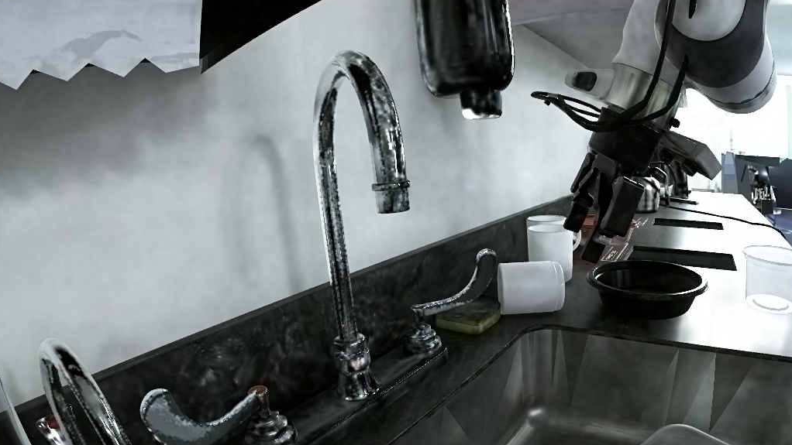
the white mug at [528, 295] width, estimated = 2.7 inches
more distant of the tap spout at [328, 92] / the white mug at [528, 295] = the white mug
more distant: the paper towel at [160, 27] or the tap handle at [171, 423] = the tap handle
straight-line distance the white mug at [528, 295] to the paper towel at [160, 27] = 19.4 inches
